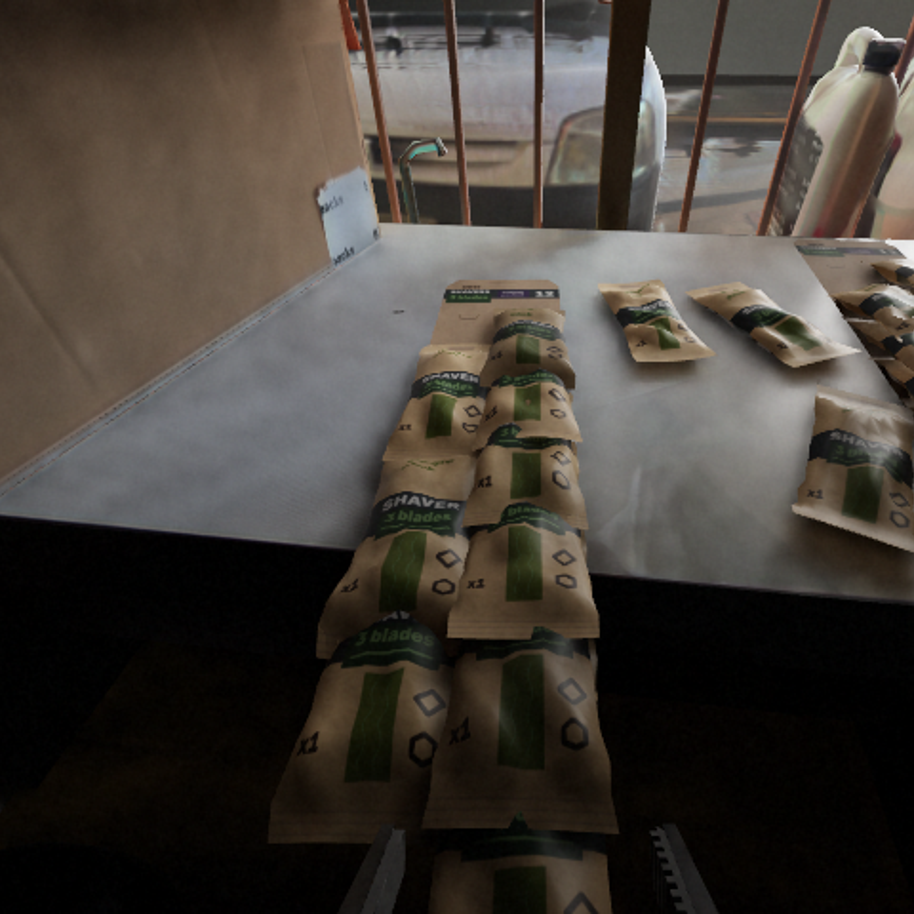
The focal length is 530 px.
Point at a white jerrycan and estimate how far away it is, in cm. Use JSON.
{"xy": [855, 96], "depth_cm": 60.0}
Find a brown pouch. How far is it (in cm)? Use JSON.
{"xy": [553, 762], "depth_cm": 18.6}
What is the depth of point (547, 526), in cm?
26.2
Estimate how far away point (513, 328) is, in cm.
41.4
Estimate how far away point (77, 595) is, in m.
0.275
